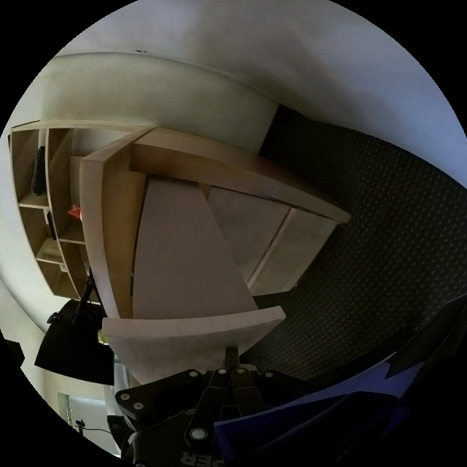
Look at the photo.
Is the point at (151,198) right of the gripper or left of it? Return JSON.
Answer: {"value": "left"}
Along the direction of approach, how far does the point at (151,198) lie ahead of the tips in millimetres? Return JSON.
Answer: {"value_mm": 61}
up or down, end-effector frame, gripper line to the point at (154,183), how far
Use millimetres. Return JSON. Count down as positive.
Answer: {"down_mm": -211}
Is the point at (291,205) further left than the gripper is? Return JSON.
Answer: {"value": false}
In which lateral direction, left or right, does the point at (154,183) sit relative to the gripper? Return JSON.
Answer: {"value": "left"}
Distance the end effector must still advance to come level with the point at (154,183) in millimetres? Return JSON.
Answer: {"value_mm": 100}
